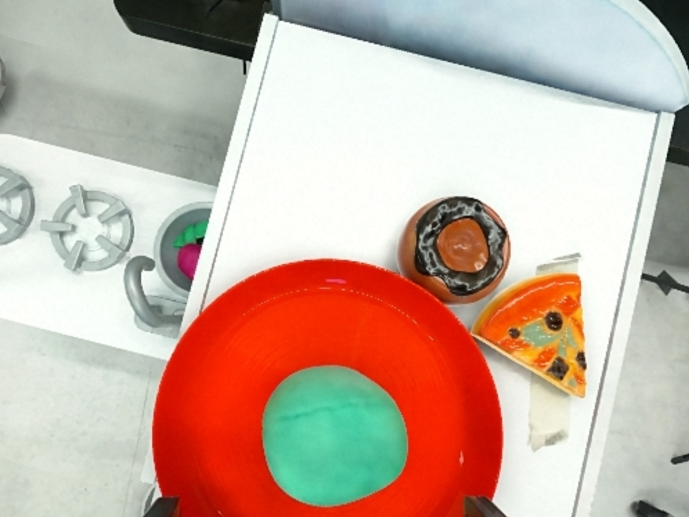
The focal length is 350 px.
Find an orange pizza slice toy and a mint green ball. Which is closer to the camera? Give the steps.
Orange pizza slice toy: at (540, 324), depth ≈ 19.3 cm
Mint green ball: at (364, 443), depth ≈ 14.0 cm
Depths: 14.0 < 19.3
Answer: mint green ball
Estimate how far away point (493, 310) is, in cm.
19.5
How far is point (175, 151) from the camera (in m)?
1.05
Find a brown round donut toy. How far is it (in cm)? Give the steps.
Position in the image: (466, 238)
Endpoints: (410, 217), (502, 280)
Size in pixels = √((502 - 410)² + (280 - 217)²) = 112 px
Actual size ≈ 5.8 cm
Distance from the camera = focal length × actual size / size in pixels = 350 × 5.8 / 112 = 18.1 cm
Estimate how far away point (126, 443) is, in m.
1.01
